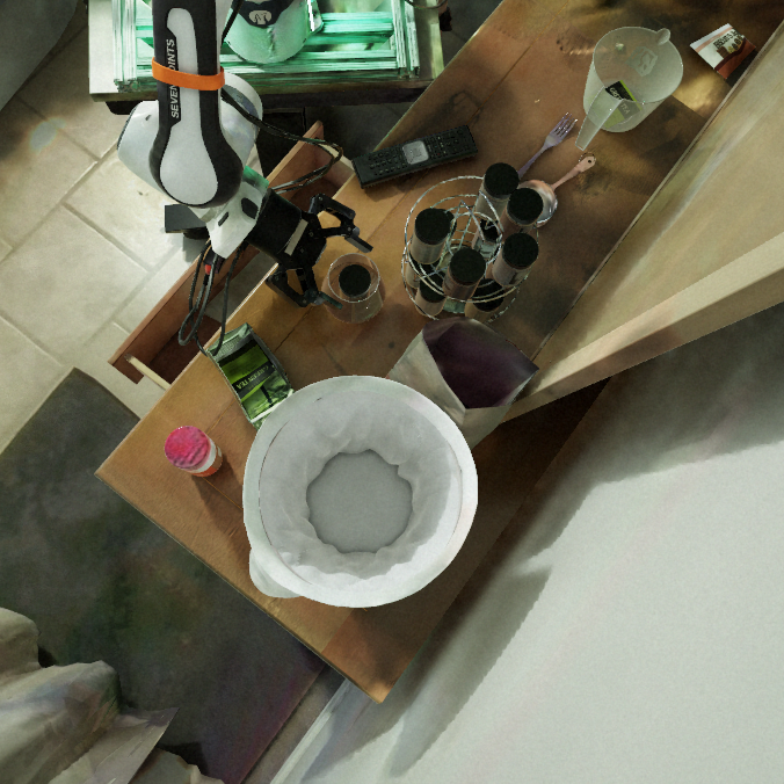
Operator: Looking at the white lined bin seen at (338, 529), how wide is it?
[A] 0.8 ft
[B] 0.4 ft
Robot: [A]
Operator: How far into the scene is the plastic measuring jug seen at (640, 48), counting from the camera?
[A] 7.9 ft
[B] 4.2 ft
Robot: [B]
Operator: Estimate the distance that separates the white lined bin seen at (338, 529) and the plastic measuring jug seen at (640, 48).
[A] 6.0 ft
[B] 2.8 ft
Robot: [B]
